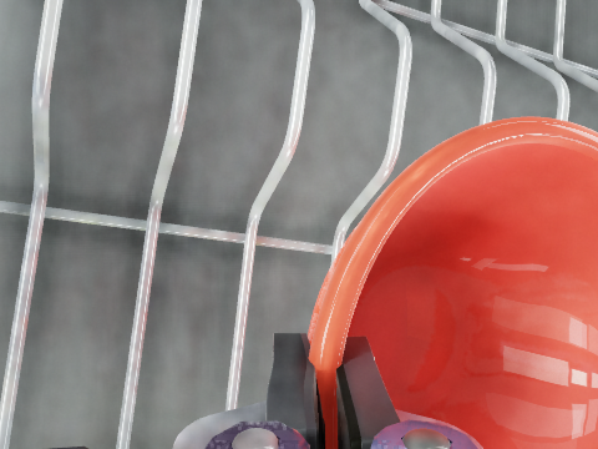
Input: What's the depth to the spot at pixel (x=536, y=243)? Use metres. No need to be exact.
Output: ~0.14 metres
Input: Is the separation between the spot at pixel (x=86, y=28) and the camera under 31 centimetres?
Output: Yes
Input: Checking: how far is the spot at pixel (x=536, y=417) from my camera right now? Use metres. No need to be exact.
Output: ~0.15 metres
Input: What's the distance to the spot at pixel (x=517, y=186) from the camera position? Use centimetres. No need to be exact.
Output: ~13 centimetres
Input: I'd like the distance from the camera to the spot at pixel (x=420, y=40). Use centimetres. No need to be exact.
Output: ~20 centimetres
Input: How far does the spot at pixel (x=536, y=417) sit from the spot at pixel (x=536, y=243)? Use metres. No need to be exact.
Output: ~0.05 metres
